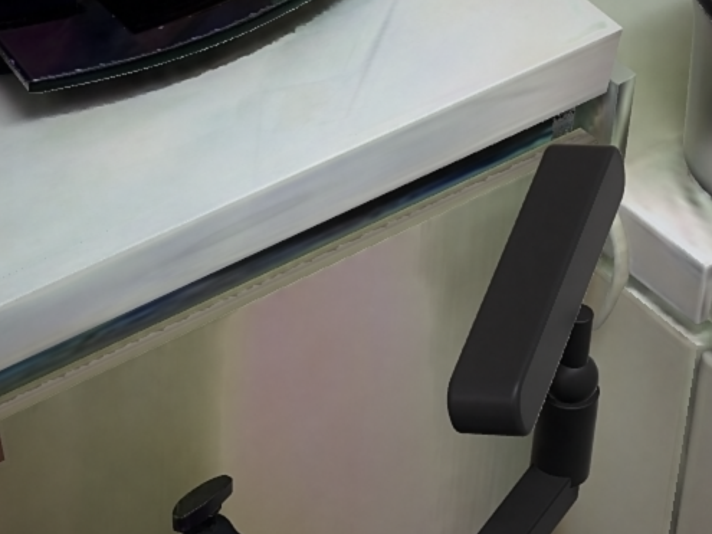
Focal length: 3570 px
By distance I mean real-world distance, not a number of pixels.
What is the direct line distance between the spot at pixel column 387, row 277 and the spot at pixel column 328, row 363?

approx. 0.06 m

From where this photo was taken, how far away is the spot at pixel column 276, row 69?

approx. 2.12 m

How far into the scene is the spot at pixel column 144, row 267, counting from the camera?

approx. 2.00 m

